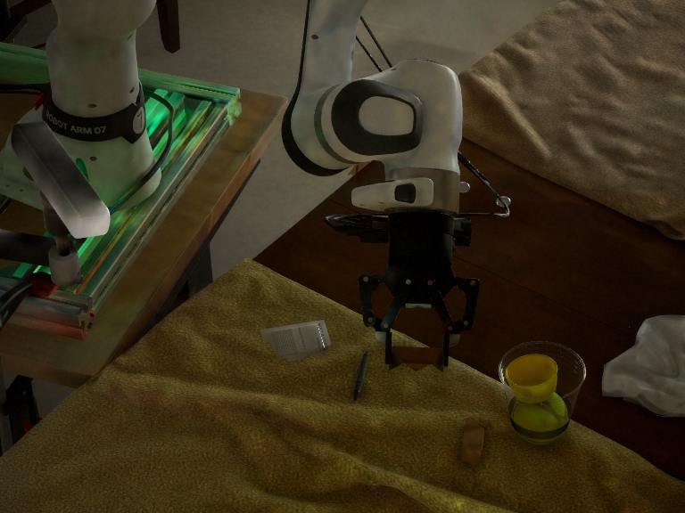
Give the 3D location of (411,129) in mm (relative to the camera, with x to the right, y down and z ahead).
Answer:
(79, -145, 2503)

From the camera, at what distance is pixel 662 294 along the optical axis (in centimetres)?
272.6

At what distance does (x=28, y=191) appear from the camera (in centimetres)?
281.6

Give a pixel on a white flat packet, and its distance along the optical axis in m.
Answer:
(313, 336), 2.665 m

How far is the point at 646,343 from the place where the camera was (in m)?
2.627

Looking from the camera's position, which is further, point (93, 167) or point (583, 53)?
point (583, 53)

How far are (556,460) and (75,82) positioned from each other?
74.8cm

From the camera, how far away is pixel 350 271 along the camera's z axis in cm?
277.3

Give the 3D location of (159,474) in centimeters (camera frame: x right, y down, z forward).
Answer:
(-20.8, 24.7, 248.7)

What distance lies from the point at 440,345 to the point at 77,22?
22.93 inches

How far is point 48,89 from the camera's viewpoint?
2767 millimetres

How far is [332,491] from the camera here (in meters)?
2.458

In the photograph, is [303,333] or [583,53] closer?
[303,333]

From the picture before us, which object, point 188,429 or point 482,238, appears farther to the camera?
point 482,238

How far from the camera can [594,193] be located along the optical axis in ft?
9.432

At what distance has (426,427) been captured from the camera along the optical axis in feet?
8.310

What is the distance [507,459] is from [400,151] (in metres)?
0.372

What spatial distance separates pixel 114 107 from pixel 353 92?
0.372 meters
